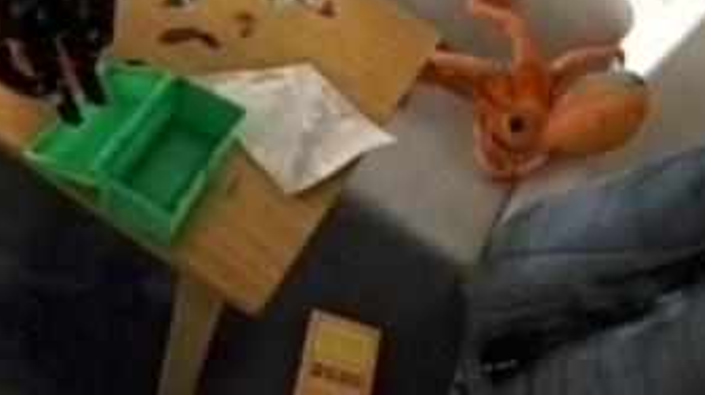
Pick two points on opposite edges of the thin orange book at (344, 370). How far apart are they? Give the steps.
True span: about 13.0 cm
Edge pixels: (302, 361), (373, 377)
Span in the image = sqrt((373 - 302)^2 + (377 - 361)^2) = 73 px
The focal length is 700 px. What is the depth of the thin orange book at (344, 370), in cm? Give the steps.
Depth = focal length * true span / span in the image = 700 * 13.0 / 73 = 124.7 cm
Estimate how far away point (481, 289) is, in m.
0.839
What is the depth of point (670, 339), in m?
0.645
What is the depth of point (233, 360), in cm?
115.2
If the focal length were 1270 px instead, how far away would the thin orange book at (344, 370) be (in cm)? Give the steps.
Depth = focal length * true span / span in the image = 1270 * 13.0 / 73 = 226.2 cm
